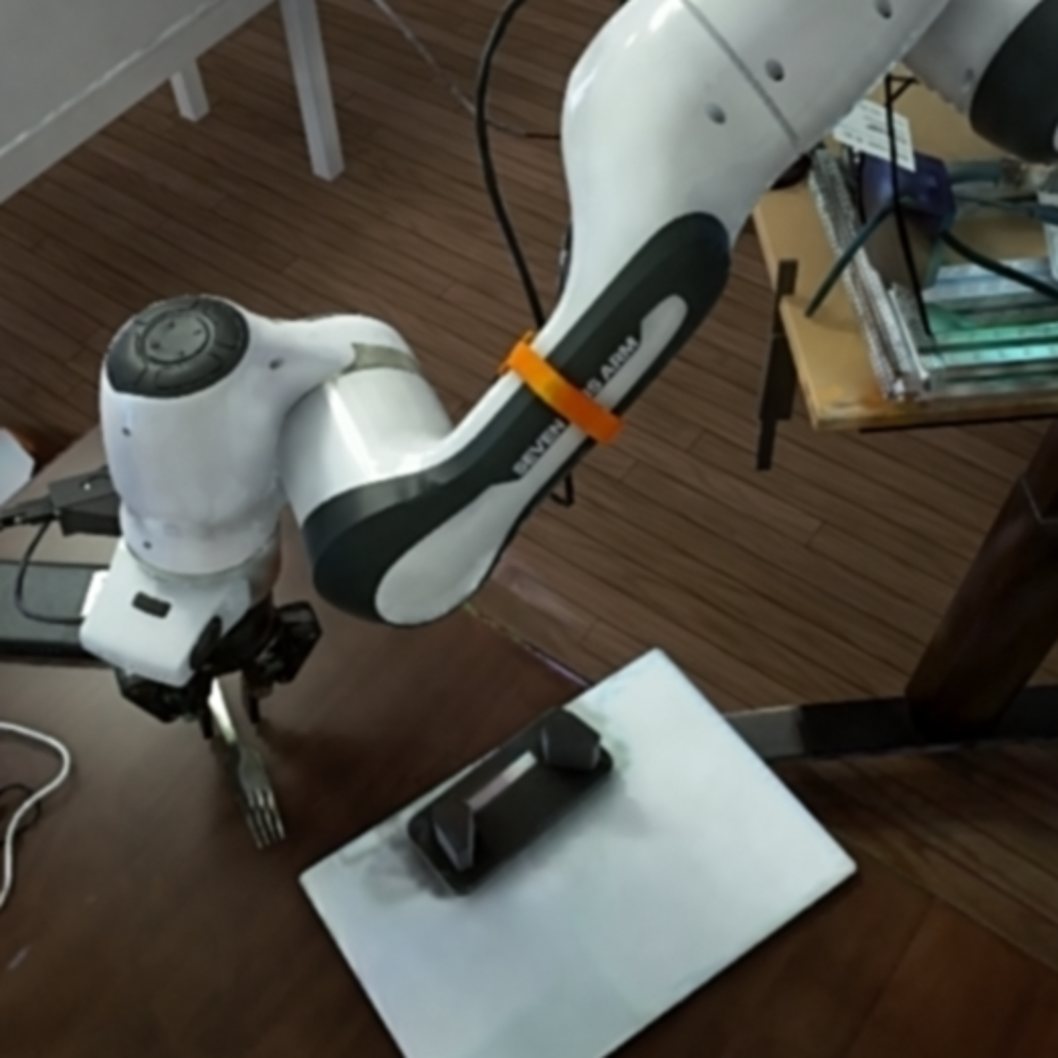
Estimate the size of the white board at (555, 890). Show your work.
True span ≈ 29.9 cm
Edges: (381, 1019), (750, 747)
Span in pixels = √((750 − 381)² + (1019 − 747)²) = 458 px
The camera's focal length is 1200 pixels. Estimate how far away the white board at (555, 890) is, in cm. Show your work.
Distance = focal length × true span ÷ span in pixels = 1200 × 29.9 ÷ 458 = 78.3 cm
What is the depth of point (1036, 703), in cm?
152.6
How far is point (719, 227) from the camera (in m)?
0.544
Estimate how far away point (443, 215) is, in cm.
232.2
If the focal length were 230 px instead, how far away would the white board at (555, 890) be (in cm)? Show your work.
Distance = focal length × true span ÷ span in pixels = 230 × 29.9 ÷ 458 = 15.0 cm
